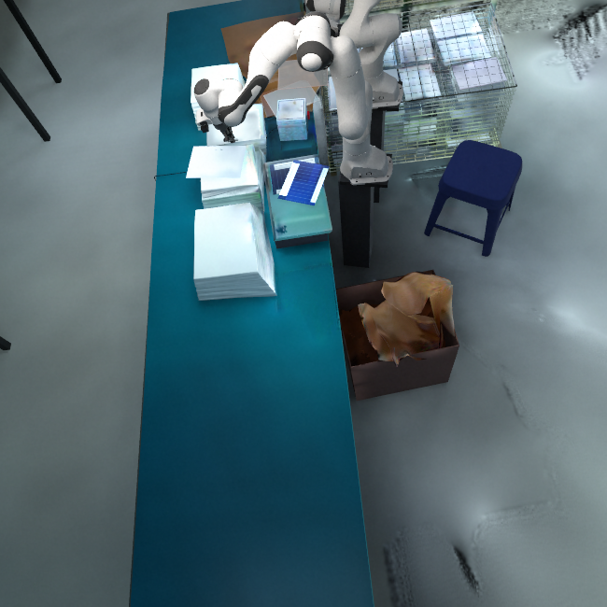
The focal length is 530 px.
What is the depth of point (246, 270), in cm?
203.5
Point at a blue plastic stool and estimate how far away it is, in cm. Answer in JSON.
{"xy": [479, 162], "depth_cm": 261.2}
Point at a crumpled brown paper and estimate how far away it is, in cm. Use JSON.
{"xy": [403, 294], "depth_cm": 230.3}
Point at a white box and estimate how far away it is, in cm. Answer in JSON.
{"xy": [291, 129], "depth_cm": 238.0}
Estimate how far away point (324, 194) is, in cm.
218.1
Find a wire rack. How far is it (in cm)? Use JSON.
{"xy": [462, 110], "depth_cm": 282.2}
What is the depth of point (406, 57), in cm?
282.6
